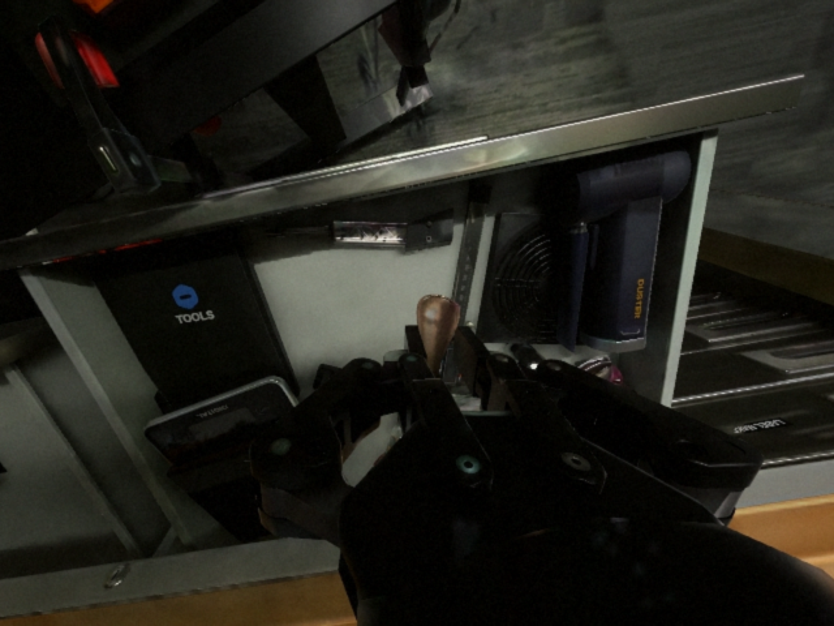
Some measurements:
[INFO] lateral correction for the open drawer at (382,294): Left
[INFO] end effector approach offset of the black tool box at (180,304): 0.101 m
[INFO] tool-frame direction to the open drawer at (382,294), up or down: Down
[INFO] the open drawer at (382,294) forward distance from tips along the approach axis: 0.133 m
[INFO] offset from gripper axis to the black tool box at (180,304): 0.205 m left, 0.012 m down
